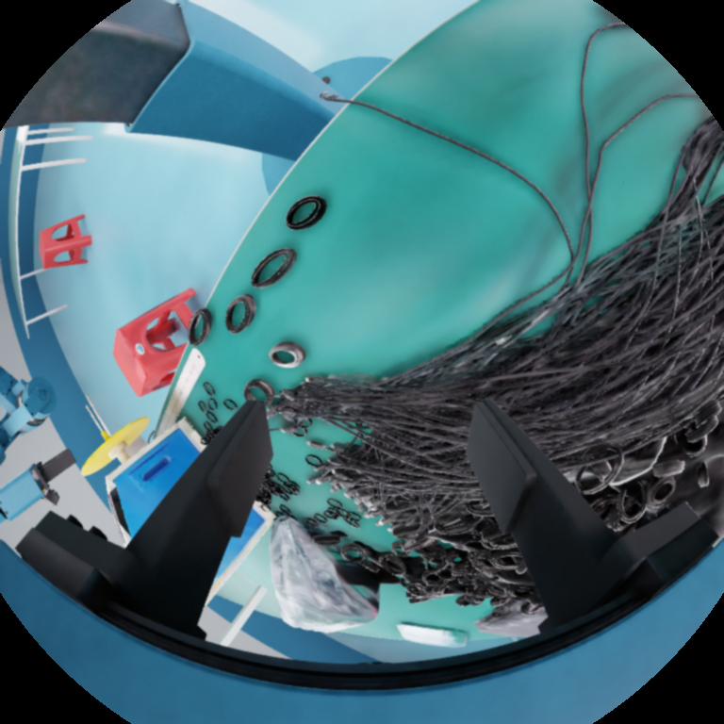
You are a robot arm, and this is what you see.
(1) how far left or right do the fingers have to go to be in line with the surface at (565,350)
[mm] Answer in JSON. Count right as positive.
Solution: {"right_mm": 184}
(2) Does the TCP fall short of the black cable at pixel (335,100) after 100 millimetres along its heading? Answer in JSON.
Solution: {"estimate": true}
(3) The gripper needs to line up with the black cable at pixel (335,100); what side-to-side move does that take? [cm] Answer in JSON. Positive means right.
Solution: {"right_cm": -3.0}
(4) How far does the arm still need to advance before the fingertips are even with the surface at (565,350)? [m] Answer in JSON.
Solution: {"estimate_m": 0.132}
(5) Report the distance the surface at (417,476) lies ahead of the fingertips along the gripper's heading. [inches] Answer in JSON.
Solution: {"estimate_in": 6.6}
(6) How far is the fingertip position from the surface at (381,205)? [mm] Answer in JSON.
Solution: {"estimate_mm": 235}
